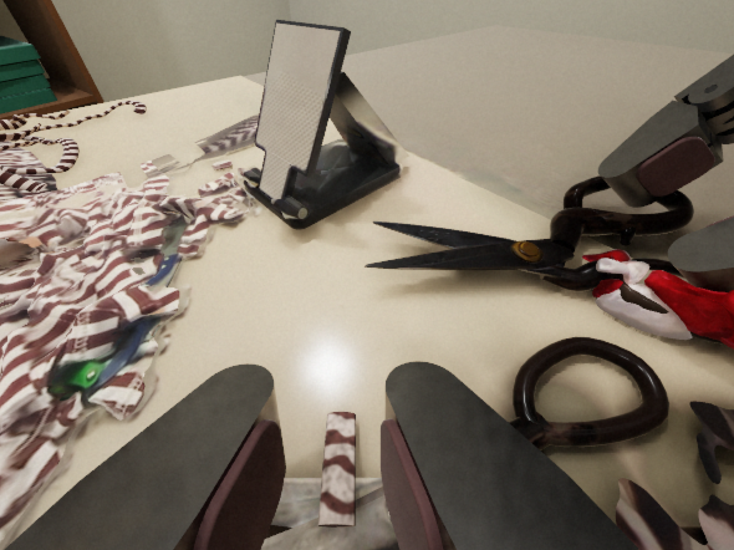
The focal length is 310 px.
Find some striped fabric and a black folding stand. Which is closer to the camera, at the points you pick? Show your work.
Striped fabric: pixel (246, 127), depth ≈ 34.3 cm
Black folding stand: pixel (311, 183), depth ≈ 24.3 cm
Depths: 24.3 < 34.3
Closer to the camera: black folding stand
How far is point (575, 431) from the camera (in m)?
0.115
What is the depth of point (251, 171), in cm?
24.1
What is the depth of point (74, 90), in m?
1.142
